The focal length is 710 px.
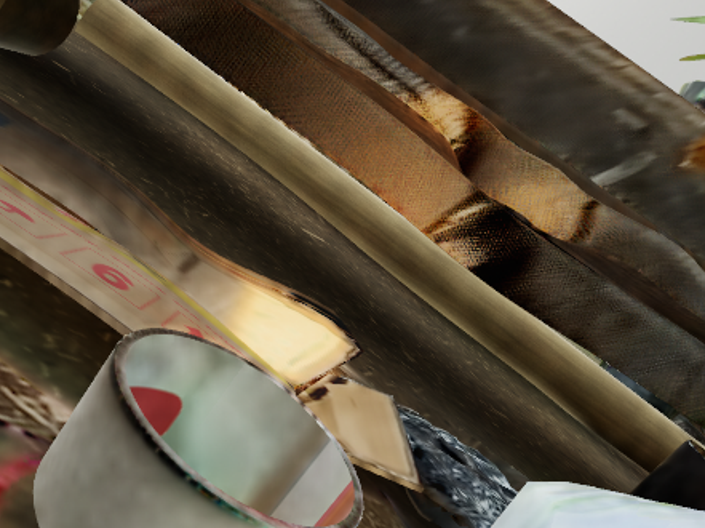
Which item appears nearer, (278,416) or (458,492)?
(278,416)

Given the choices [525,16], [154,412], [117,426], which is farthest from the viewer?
[525,16]

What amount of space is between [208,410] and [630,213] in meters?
0.416

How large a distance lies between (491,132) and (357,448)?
0.253 metres

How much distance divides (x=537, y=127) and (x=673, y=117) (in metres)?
0.092

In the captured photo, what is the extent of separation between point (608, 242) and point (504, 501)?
0.199m

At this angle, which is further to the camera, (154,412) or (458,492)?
(458,492)

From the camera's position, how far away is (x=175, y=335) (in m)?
0.212

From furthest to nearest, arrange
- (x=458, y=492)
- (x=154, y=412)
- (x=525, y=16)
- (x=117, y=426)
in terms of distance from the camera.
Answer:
(x=525, y=16) > (x=458, y=492) > (x=154, y=412) > (x=117, y=426)

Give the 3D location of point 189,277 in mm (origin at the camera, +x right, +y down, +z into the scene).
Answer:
(-109, 9, 460)

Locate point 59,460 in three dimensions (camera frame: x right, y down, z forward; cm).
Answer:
(-7.6, 5.1, 17.3)

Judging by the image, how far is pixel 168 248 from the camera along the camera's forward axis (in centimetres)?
48.0

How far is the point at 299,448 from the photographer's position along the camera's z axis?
0.743ft

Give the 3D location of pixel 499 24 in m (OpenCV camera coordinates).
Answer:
(0.101, -0.169, 0.528)

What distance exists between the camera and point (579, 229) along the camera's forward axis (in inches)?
20.30

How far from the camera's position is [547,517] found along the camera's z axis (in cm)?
20.7

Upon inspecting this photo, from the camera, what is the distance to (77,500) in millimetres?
164

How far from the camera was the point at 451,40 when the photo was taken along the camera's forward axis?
52.8 cm

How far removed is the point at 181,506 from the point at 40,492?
48mm

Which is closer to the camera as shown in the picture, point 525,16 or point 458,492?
point 458,492

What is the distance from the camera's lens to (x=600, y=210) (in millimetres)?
514

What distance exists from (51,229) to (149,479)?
0.191 metres

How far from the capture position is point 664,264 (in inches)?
20.34
